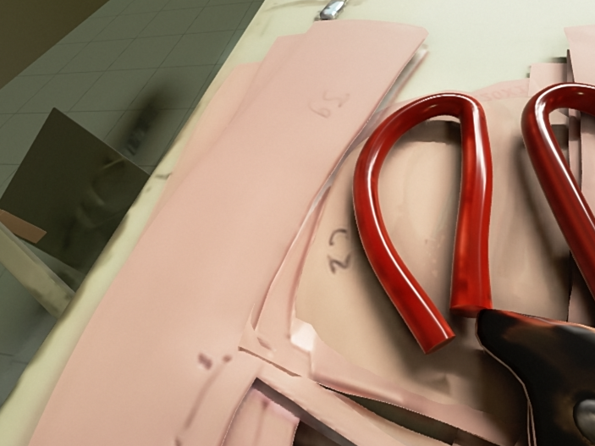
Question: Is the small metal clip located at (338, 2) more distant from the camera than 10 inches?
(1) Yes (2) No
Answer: 2

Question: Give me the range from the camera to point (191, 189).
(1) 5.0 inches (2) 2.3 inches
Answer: 1

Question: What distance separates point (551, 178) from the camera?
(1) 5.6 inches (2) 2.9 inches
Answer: 2

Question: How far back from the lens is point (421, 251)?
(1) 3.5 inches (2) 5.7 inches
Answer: 1

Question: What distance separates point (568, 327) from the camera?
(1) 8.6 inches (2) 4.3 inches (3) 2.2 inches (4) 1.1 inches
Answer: 3

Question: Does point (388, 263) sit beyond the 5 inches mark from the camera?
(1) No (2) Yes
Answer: 1

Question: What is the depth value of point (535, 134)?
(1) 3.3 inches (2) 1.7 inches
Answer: 1

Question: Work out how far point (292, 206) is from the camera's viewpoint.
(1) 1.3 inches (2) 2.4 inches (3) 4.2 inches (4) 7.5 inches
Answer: 3

